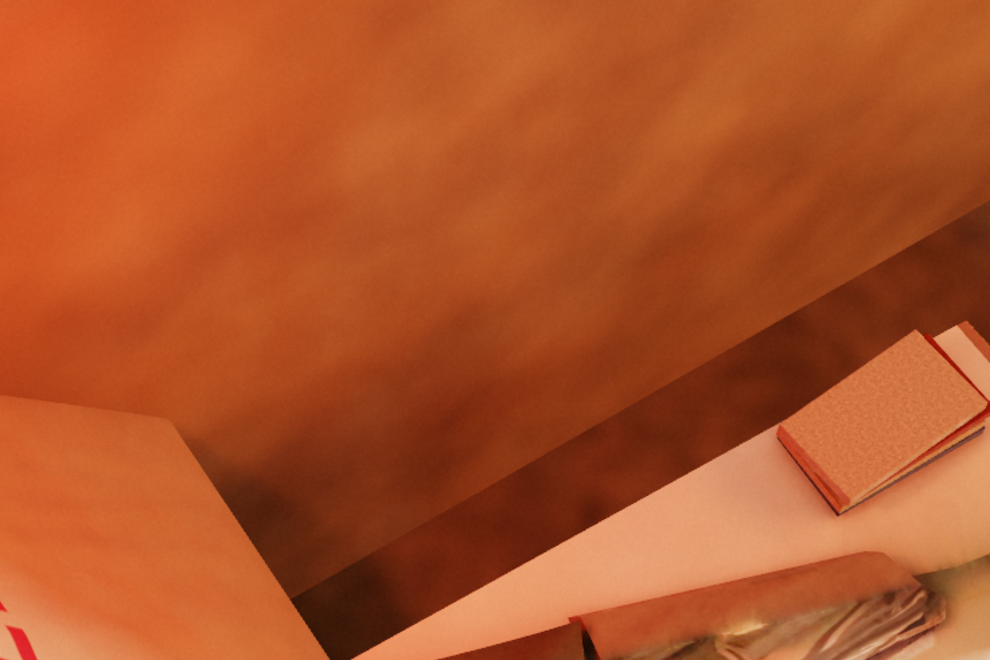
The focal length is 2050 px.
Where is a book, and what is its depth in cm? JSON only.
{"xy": [908, 402], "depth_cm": 239.4}
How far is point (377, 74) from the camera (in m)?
2.158
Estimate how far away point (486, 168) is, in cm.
244.2
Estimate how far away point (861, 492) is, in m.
2.351
